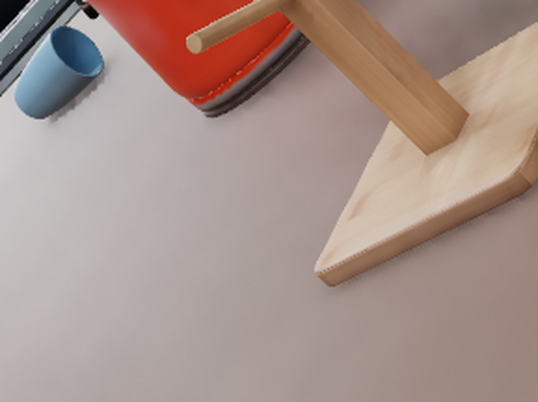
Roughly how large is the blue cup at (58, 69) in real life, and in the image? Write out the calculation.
Physical span ≈ 12.0 cm
Edges: (20, 107), (89, 39)
Span in the image = √((89 - 20)² + (107 - 39)²) = 97 px
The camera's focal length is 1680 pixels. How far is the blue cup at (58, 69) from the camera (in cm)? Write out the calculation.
Depth = focal length · physical span / span in the image = 1680 · 12.0 / 97 = 207.8 cm
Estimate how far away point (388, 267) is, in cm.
91.0
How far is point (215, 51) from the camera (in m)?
1.381
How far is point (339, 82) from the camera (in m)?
1.230
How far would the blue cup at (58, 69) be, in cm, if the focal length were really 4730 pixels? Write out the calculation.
Depth = focal length · physical span / span in the image = 4730 · 12.0 / 97 = 585.2 cm
